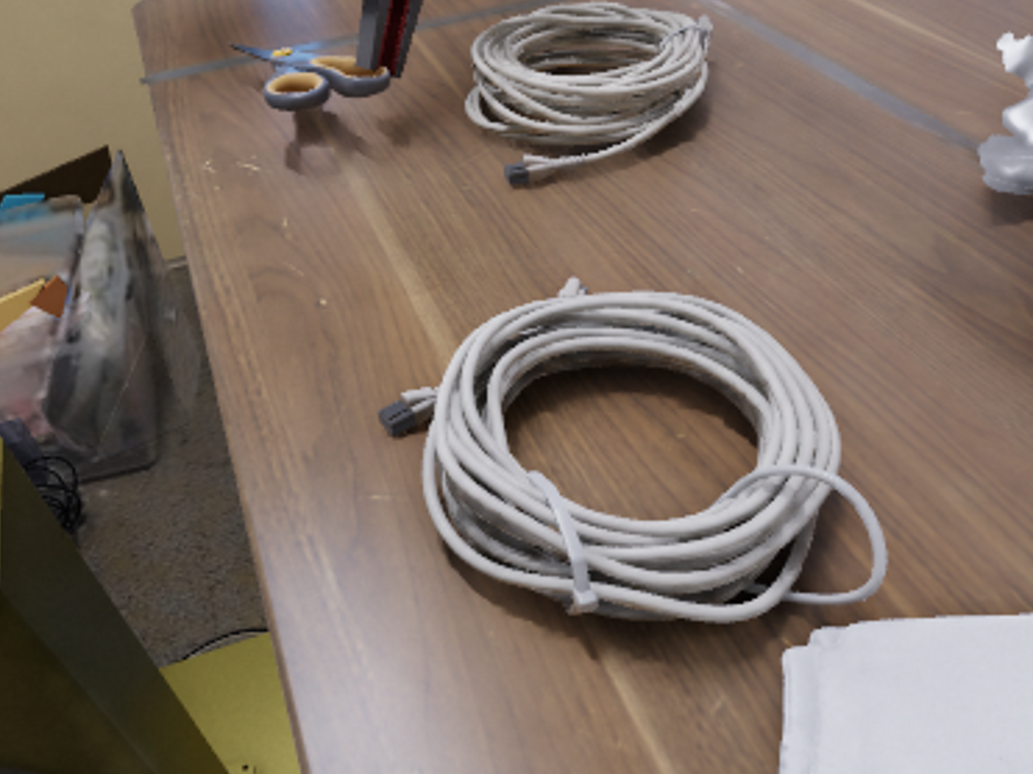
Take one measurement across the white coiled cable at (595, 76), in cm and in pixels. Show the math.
Actual span ≈ 17.0 cm
Edges: (468, 116), (709, 42)
Apparent span = √((709 - 468)² + (116 - 42)²) = 252 px
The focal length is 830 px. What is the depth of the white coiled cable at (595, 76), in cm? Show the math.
Distance = focal length × actual span / apparent span = 830 × 17.0 / 252 = 56.0 cm
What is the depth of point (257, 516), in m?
0.345
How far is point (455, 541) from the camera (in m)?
0.309
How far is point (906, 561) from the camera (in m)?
0.307
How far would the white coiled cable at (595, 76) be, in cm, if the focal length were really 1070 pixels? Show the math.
Distance = focal length × actual span / apparent span = 1070 × 17.0 / 252 = 72.2 cm
